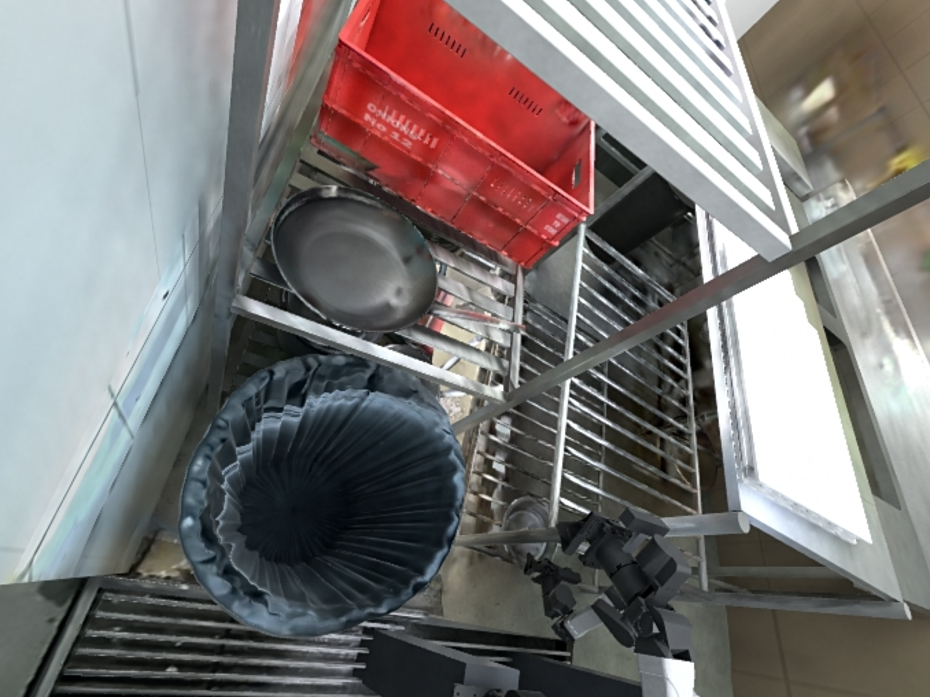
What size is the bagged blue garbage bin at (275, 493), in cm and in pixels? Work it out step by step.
True span ≈ 50.4 cm
Edges: (313, 637), (331, 354)
Span in the image = √((331 - 313)² + (637 - 354)²) = 284 px
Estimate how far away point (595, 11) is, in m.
0.44
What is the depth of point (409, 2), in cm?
96.2
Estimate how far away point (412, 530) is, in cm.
93.7
